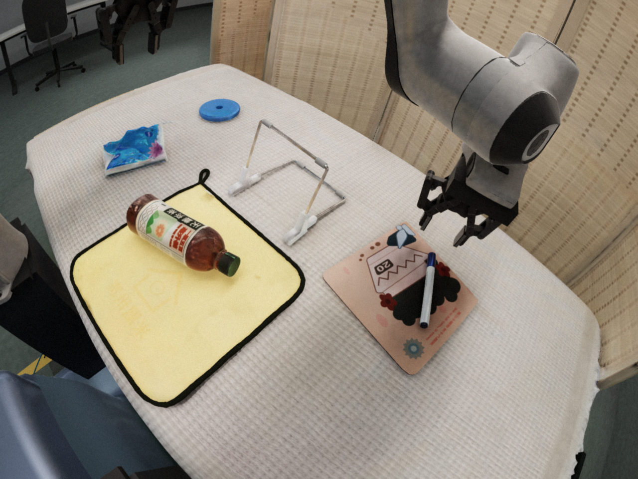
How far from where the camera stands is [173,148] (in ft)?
1.93

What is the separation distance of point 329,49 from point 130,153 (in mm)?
728

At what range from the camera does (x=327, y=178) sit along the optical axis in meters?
0.60

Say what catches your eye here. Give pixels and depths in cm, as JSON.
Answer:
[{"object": "blue round disc", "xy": [217, 111], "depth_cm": 67.4}, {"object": "silver wire stand", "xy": [294, 233], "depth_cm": 48.1}, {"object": "blue tissue pack", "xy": [127, 151], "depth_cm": 52.3}, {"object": "tea bottle", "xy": [144, 219], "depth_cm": 39.1}]

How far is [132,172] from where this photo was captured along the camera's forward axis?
20.68 inches

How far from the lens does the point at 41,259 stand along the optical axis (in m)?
0.42

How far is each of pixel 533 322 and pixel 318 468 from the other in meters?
0.46

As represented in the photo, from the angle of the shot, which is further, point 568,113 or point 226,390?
point 568,113

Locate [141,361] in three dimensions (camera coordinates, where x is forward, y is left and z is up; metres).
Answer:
(0.322, 0.225, -0.155)

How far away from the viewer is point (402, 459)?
306 mm

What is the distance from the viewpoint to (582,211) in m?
0.65

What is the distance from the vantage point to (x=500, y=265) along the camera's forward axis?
1.758 feet

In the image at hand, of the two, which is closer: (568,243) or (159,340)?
(159,340)

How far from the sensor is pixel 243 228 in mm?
485

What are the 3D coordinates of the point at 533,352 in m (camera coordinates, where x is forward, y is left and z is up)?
(0.426, -0.382, -0.200)

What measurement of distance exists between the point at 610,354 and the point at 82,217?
1090 millimetres

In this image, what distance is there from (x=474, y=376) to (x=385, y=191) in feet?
1.26

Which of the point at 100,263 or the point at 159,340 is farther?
the point at 100,263
